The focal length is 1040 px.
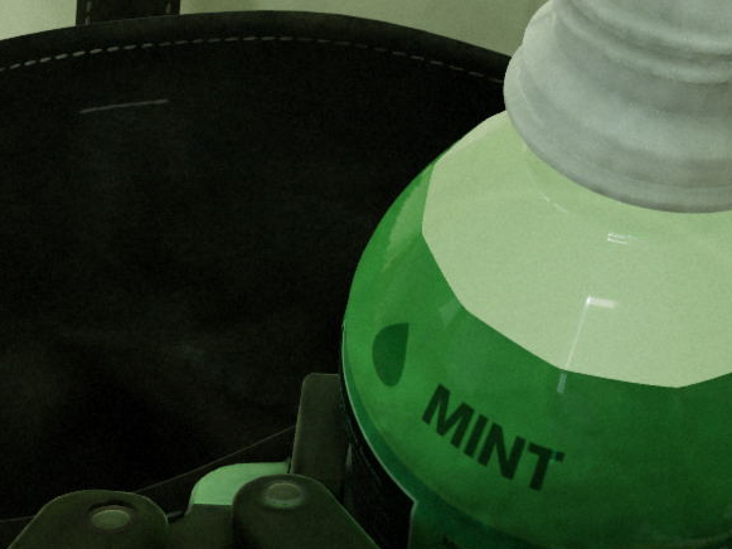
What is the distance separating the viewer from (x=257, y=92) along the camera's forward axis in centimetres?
31.3

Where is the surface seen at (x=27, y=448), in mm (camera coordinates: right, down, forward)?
(-138, 71, 426)

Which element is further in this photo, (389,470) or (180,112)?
(180,112)

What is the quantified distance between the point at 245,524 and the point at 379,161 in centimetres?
23.1

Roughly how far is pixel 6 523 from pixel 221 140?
16.1 centimetres

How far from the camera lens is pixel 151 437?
0.525 meters

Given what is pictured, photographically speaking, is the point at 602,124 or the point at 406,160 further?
the point at 406,160

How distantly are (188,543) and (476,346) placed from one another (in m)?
0.039

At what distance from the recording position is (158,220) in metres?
0.355

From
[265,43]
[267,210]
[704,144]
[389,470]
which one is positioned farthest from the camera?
[267,210]

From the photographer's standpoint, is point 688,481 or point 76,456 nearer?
point 688,481

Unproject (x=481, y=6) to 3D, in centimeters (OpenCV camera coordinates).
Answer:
(4.4, -10.1, 39.1)

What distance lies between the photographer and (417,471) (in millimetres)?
122

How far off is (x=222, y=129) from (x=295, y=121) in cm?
2.3

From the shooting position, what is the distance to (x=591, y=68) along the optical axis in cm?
9.7

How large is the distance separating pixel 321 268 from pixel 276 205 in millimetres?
34

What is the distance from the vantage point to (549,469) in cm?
11.2

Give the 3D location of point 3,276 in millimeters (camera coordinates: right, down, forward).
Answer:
(-126, 1, 362)

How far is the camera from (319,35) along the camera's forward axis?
290 mm

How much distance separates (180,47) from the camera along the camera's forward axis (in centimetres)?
29.5

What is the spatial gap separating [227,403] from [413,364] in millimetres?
326

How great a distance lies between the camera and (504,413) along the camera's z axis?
0.112 m

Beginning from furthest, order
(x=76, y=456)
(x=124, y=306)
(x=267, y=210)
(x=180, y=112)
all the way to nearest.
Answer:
(x=76, y=456) > (x=124, y=306) > (x=267, y=210) > (x=180, y=112)
